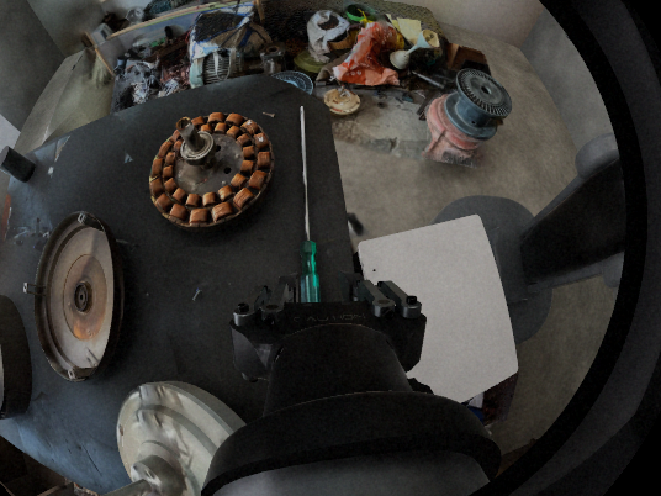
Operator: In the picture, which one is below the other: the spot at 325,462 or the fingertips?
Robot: The spot at 325,462
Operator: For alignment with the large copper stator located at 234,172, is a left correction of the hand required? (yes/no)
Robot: Yes
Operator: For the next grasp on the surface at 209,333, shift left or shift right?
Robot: left
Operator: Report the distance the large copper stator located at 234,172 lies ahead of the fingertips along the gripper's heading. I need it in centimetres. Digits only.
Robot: 5.1
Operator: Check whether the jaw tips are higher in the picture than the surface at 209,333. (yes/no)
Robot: Yes
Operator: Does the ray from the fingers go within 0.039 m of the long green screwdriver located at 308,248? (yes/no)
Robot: Yes
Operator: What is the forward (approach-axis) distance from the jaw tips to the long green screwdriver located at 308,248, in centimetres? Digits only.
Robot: 3.9
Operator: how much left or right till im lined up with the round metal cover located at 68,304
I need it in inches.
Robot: left 13.0
